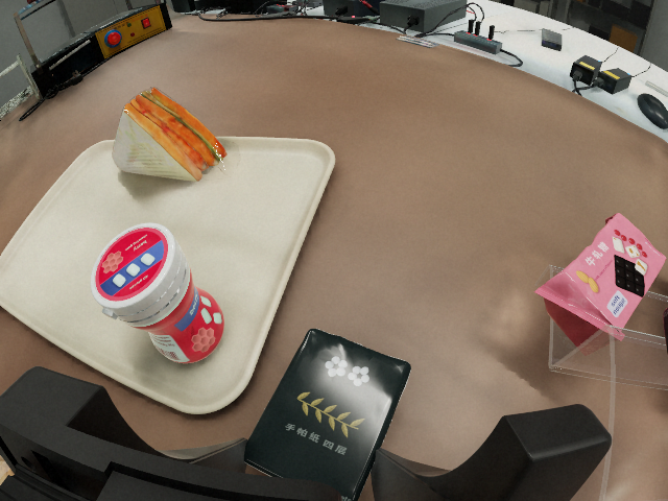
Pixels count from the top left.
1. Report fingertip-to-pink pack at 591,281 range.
6.6 in
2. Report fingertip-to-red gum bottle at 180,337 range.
3.9 in
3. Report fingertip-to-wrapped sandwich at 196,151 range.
11.1 in
